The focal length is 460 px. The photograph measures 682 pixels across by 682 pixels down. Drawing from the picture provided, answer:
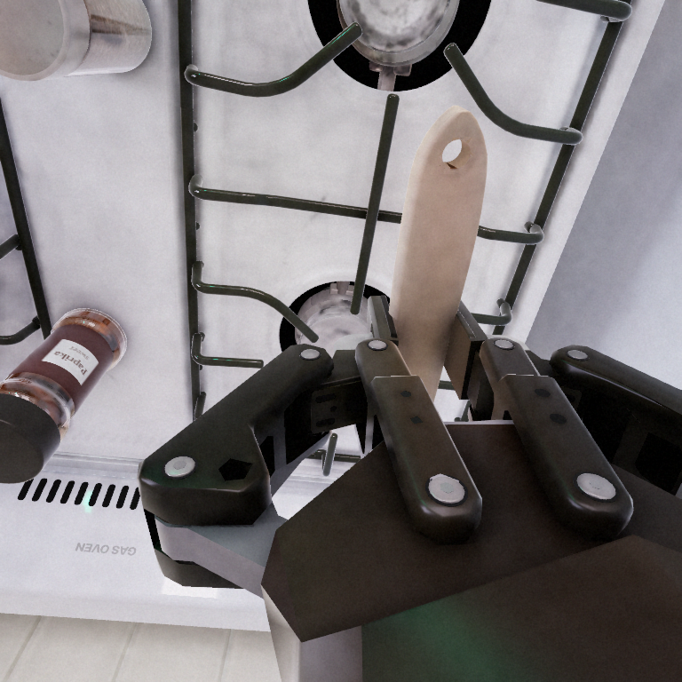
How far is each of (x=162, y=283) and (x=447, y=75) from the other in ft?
0.74

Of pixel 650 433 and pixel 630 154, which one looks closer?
pixel 650 433

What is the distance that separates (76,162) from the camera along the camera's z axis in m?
0.28

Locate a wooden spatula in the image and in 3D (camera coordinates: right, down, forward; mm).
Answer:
(438, 233), at (28, -31, 132)

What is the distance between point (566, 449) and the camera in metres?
0.08

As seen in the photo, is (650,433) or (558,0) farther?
(558,0)

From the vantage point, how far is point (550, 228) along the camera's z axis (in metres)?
0.30

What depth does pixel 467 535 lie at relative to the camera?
73 mm

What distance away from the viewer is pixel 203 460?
86 mm

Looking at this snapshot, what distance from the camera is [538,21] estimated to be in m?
0.26

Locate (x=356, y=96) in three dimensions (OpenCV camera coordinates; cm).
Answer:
(0.9, -14.9, 28.1)

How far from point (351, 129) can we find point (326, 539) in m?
0.27

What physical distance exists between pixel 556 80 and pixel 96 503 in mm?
451

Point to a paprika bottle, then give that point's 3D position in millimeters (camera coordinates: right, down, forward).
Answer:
(39,381), at (-172, 23, 264)

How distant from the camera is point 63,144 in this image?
0.27 metres

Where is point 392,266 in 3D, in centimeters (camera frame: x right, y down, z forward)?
(3.8, -5.5, 34.2)

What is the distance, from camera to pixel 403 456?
0.08m

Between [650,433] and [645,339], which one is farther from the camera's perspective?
[645,339]

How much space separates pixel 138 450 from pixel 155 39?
31.1 centimetres

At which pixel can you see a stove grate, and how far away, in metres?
(194, 75), 0.232 metres
